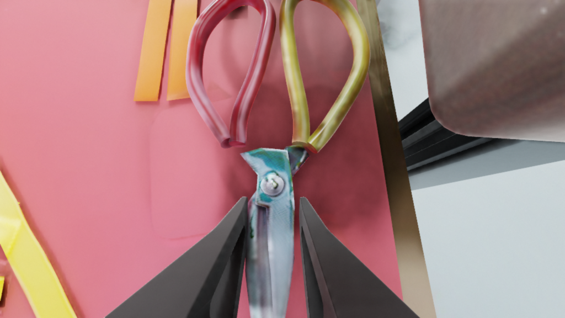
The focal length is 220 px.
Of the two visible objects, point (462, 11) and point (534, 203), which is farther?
point (534, 203)

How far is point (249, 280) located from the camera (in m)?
0.113

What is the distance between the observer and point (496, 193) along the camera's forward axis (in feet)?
2.872

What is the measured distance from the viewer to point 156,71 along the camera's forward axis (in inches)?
6.69

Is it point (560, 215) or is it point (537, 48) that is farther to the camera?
point (560, 215)

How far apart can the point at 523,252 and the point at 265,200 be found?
118.1 centimetres

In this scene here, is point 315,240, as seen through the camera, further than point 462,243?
No

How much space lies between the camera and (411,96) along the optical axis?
0.979 meters

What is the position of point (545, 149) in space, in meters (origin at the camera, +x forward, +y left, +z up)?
(0.214, -0.251, 0.009)

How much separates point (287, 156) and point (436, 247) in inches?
37.83

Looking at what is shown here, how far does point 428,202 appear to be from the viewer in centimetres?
86.7

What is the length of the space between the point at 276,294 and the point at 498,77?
129 millimetres

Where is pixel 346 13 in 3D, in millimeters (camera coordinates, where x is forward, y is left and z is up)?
(133, -38, 86)

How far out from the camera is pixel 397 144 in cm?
15.9

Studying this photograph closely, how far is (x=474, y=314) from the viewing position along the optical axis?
773 mm

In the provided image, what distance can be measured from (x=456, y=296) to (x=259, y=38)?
1059mm

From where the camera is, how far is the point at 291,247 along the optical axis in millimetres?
112
